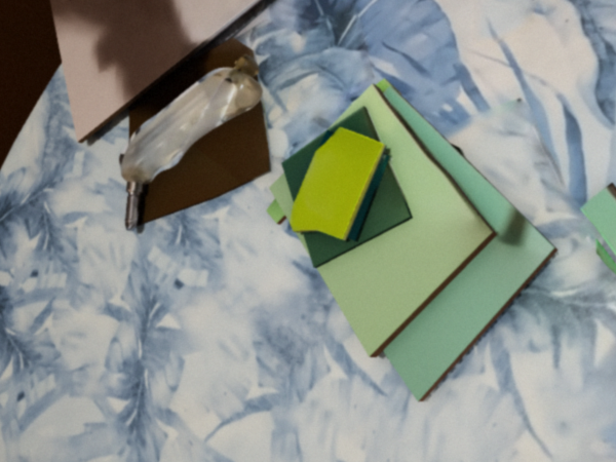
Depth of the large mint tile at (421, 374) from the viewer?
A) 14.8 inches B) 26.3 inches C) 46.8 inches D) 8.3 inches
A) 14.8 inches

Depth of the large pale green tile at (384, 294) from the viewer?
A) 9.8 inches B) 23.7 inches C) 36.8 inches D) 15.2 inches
D) 15.2 inches

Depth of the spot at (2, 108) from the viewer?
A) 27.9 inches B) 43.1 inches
B) 43.1 inches

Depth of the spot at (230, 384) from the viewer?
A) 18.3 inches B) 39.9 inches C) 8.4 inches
A) 18.3 inches

